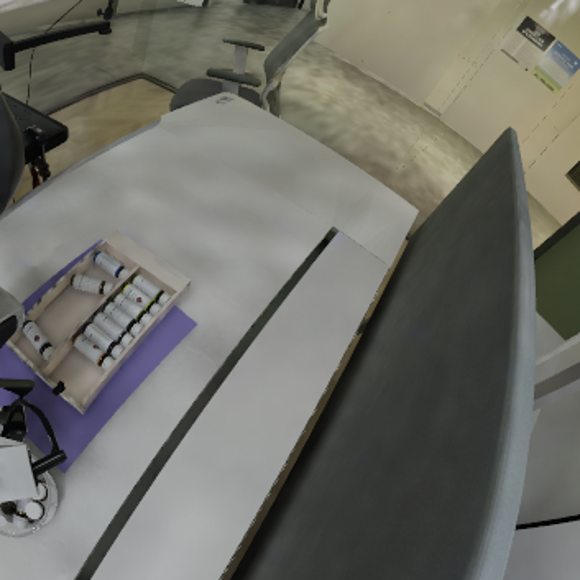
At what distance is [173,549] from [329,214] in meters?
0.783

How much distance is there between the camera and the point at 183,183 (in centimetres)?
78.3

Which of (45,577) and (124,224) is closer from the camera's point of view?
(45,577)

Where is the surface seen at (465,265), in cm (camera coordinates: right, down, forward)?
(24.0, -3.9, 45.6)

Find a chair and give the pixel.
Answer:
(273,101)

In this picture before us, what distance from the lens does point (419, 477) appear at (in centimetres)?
23.4

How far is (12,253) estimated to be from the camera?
1.787 ft

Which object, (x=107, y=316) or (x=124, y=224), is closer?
(x=107, y=316)

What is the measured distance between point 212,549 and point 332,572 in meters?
0.251

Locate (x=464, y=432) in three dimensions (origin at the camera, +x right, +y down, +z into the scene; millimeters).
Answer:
(125, 101, 223)

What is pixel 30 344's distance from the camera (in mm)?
471

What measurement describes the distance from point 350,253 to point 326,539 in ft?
2.106

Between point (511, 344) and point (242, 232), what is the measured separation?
1.985ft

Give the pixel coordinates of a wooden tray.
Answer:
(58,321)

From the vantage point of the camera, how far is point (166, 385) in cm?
52.2

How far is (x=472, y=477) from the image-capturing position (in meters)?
0.181

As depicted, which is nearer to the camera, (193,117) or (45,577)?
(45,577)

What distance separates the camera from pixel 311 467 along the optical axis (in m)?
0.499

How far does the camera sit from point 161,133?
0.867 meters
